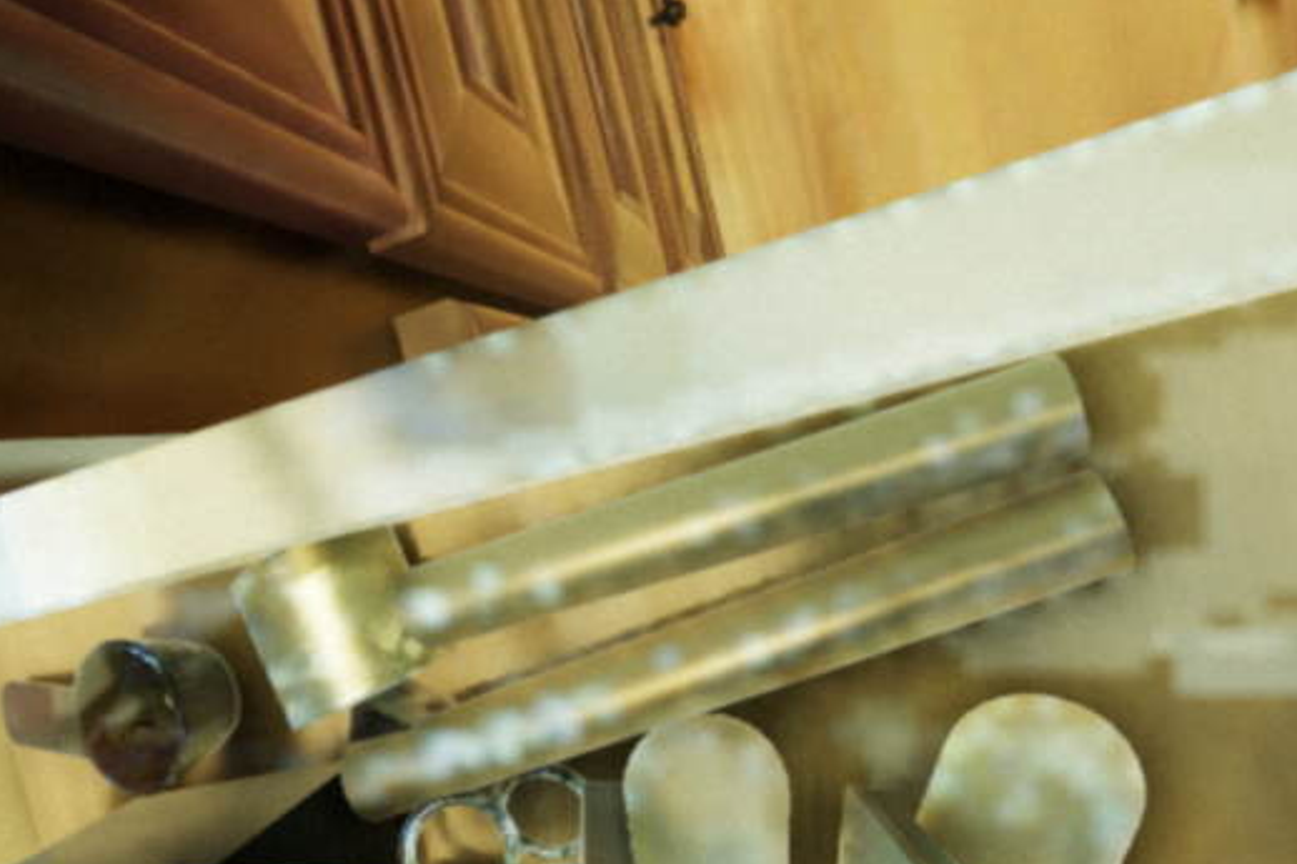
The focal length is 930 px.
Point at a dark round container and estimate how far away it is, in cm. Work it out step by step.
Location: (138, 747)
Opposite edges: (95, 646), (157, 793)
Apparent span = sqrt((157 - 95)^2 + (793 - 646)^2) = 160 px
True span: about 3.3 cm
Depth = focal length * true span / apparent span = 930 * 3.3 / 160 = 19.2 cm
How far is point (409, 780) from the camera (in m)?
0.174
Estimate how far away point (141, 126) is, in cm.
14.0
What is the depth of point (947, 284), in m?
0.090
